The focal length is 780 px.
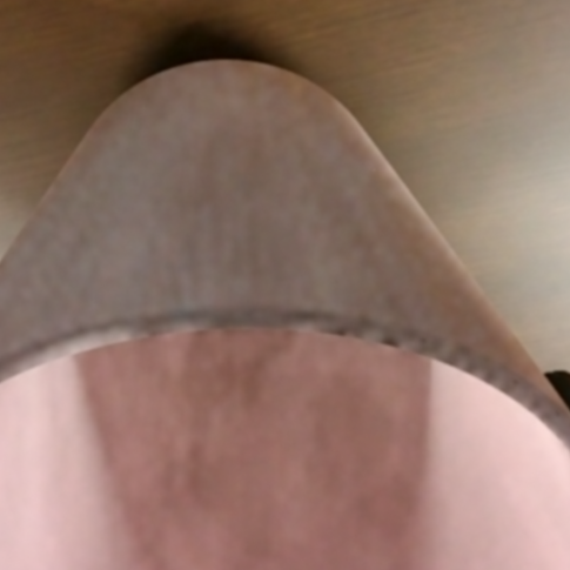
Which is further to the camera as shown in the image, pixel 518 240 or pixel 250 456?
pixel 518 240

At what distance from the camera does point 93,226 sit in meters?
0.07

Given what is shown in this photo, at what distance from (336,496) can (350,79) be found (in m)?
0.07

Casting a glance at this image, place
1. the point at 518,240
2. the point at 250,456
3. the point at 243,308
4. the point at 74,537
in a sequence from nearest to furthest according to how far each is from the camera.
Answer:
the point at 243,308 → the point at 74,537 → the point at 250,456 → the point at 518,240

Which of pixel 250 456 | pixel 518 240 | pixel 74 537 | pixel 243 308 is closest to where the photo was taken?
pixel 243 308

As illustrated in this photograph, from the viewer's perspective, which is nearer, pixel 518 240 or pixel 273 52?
pixel 273 52

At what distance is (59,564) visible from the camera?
4.31 inches

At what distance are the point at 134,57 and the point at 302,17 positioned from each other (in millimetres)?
31

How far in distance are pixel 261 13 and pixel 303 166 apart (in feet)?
0.20

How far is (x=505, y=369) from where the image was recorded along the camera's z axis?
6.3 centimetres

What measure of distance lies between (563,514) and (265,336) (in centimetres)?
7.9

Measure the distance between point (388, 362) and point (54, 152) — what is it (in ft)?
0.25

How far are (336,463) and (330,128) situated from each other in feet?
0.18

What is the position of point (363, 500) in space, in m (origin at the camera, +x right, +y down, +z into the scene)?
(0.012, 0.033, 0.123)

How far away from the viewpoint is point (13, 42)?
0.449ft

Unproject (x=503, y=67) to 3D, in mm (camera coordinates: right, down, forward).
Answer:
(41, -41, 146)

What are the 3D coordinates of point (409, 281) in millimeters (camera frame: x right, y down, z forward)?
(11, 0, 68)

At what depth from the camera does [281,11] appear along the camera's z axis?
137 millimetres

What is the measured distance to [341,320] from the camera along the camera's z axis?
0.06 m

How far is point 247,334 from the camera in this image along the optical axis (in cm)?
15.7

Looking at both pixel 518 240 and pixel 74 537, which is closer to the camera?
pixel 74 537

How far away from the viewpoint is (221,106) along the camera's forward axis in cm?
10.3

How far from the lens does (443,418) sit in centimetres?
11.5
